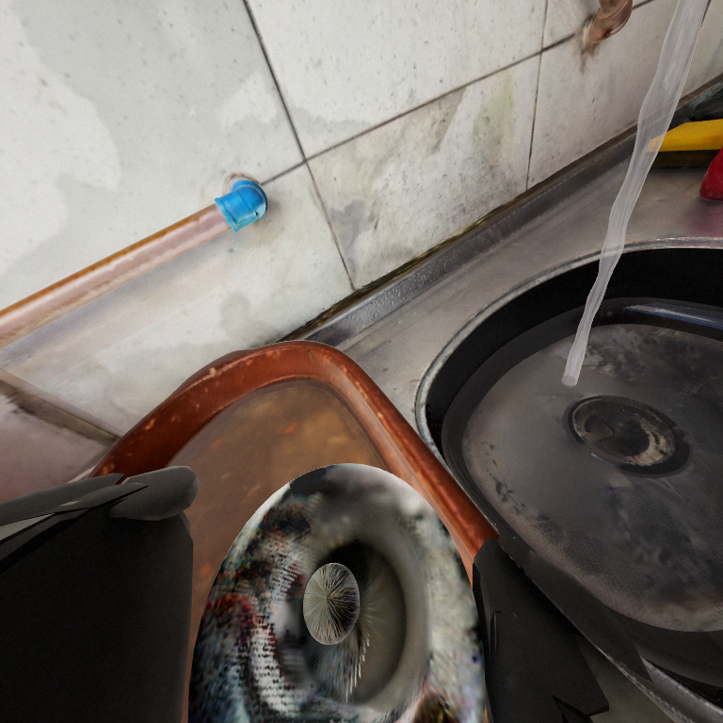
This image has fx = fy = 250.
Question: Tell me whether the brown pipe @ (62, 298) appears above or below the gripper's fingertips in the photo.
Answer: above

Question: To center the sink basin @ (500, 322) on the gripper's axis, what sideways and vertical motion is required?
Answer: right by 20.3 cm and up by 11.2 cm

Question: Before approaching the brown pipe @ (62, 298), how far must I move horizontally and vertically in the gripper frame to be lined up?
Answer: left by 23.0 cm and up by 10.2 cm

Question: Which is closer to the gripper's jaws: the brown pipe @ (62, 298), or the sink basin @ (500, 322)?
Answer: brown pipe

